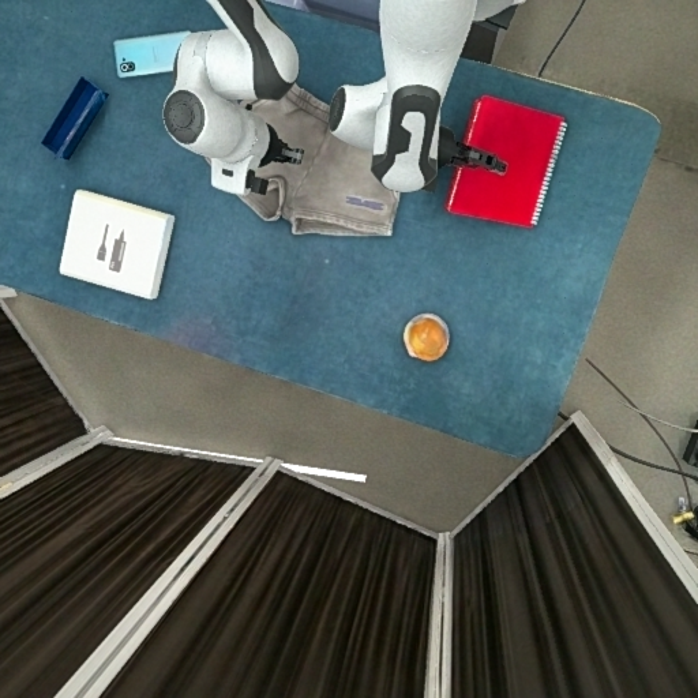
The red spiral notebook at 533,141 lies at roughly 4 feet from the camera.
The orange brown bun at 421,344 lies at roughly 5 feet from the camera.
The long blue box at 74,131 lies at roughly 5 feet from the camera.
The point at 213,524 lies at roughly 6 feet from the camera.
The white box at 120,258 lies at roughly 5 feet from the camera.
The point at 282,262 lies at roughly 5 feet from the camera.
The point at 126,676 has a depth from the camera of 4 feet.
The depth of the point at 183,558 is 5 feet.
